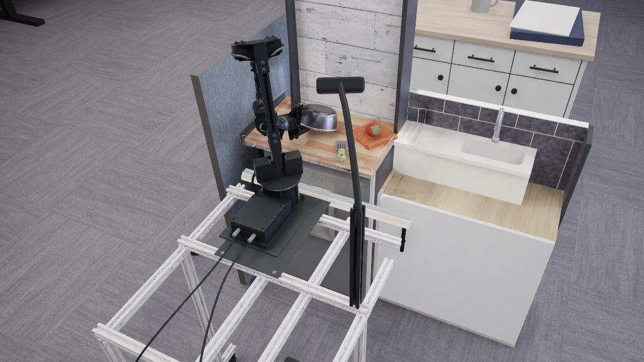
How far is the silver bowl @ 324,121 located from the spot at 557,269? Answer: My estimate is 1.05 meters.
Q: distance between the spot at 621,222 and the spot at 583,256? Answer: Somewhere around 0.28 meters.
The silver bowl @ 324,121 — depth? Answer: Around 1.37 meters.
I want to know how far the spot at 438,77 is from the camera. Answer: The camera is 2.01 meters from the spot at 438,77.
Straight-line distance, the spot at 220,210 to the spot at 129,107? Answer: Around 1.81 meters, point to point.
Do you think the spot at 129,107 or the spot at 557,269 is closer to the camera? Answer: The spot at 557,269 is nearer.
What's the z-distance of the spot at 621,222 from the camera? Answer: That's 1.94 meters.
